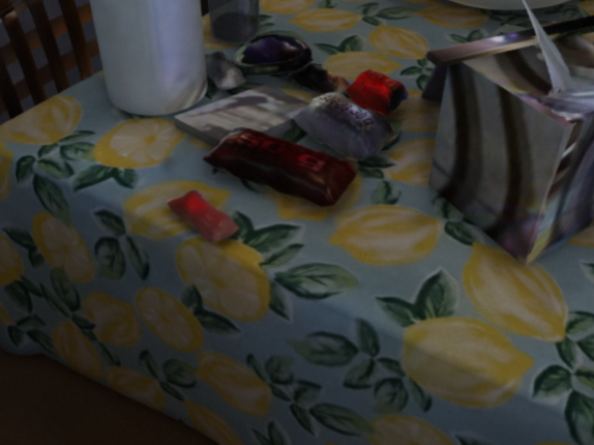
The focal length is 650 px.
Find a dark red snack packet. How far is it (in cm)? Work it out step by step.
Position in the image: (273, 159)
Edges: (219, 144), (347, 187)
Size in pixels = sqrt((347 - 219)**2 + (187 - 144)**2) = 135 px
Physical size ~ 11.7 cm
Distance = focal length * physical size / size in pixels = 650 * 11.7 / 135 = 56.3 cm
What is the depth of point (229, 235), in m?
0.49
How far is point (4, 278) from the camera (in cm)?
65.0
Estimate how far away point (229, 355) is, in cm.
53.8
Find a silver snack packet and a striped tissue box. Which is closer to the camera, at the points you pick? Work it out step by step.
Silver snack packet: at (365, 137), depth ~ 56.1 cm
Striped tissue box: at (527, 147), depth ~ 44.9 cm
Compare the depths: 44.9 < 56.1
Closer: striped tissue box
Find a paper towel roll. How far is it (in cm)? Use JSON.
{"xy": [137, 29], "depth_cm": 56.8}
